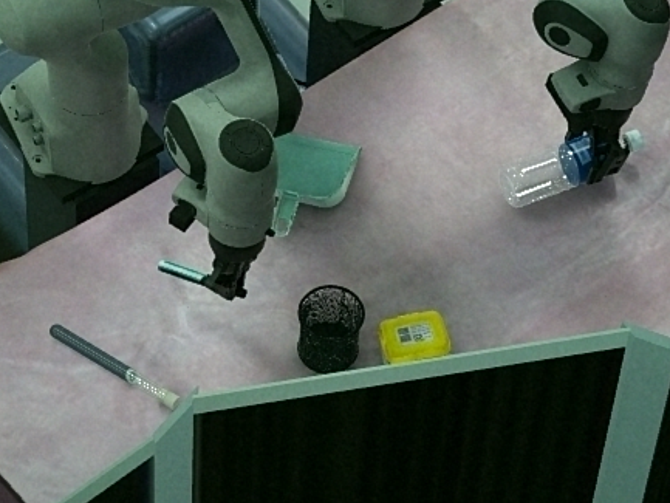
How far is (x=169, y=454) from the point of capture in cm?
334.3

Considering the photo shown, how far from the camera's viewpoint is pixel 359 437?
11.382ft

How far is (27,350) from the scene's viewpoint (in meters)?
4.549

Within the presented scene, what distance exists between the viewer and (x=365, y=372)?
3349mm

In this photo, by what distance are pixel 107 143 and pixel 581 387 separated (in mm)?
1330

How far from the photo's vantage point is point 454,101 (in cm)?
481.7

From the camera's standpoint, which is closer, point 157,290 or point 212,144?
point 212,144

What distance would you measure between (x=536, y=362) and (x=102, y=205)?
4.675ft

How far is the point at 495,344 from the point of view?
4.587m

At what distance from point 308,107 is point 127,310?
43.0cm

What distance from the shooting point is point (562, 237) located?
469.2 cm

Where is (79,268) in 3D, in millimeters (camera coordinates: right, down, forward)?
(-352, 23, 4627)

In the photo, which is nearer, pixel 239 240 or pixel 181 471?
pixel 181 471

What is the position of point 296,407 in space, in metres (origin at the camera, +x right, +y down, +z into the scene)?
(-0.039, 0.158, 3.390)

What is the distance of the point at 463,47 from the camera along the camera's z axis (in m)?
4.872

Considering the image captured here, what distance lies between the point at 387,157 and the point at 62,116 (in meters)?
0.474

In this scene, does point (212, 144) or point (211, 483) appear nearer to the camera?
point (211, 483)
